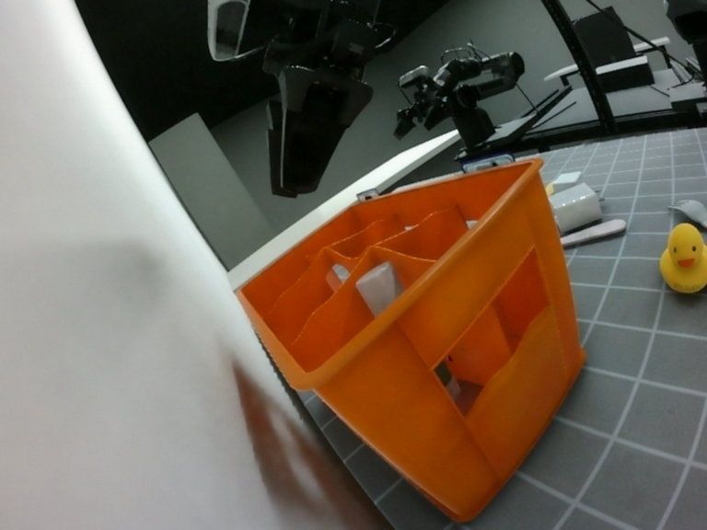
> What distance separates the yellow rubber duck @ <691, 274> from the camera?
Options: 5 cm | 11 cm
11 cm
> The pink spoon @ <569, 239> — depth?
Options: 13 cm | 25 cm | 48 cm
25 cm
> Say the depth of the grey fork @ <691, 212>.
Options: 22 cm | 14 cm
14 cm
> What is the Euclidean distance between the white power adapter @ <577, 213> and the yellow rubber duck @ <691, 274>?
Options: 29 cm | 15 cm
15 cm
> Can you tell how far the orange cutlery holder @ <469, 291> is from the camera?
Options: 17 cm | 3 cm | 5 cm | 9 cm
9 cm
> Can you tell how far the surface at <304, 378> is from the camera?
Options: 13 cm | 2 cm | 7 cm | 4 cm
7 cm
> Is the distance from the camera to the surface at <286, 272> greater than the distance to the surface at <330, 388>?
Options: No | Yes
Yes
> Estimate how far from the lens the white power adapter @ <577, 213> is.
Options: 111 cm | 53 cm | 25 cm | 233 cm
25 cm
